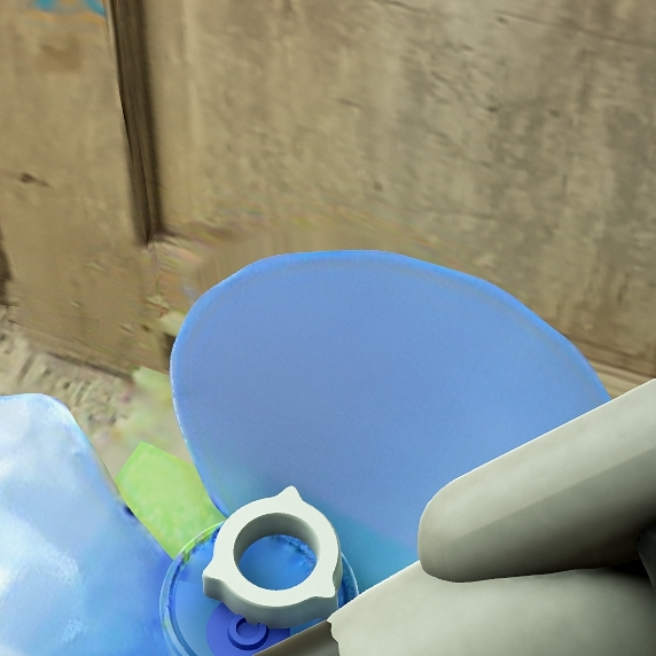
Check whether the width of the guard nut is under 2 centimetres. no
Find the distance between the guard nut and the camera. 82.7 centimetres
